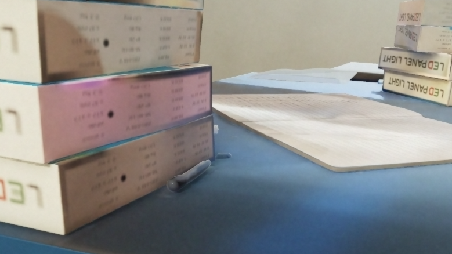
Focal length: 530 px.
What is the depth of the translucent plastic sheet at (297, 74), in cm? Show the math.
Actual size ≈ 17.0 cm
Edge pixels: (259, 72), (353, 77)
Size in pixels = sqrt((353 - 259)^2 + (77 - 72)^2) = 94 px
Depth = focal length * actual size / size in pixels = 530 * 17.0 / 94 = 95.9 cm
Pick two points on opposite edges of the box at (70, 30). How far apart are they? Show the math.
Actual size ≈ 3.7 cm
Edge pixels: (67, 80), (73, 0)
Size in pixels = sqrt((73 - 67)^2 + (80 - 0)^2) = 80 px
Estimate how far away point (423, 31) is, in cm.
77.1
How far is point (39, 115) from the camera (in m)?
0.244
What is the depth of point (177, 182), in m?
0.336
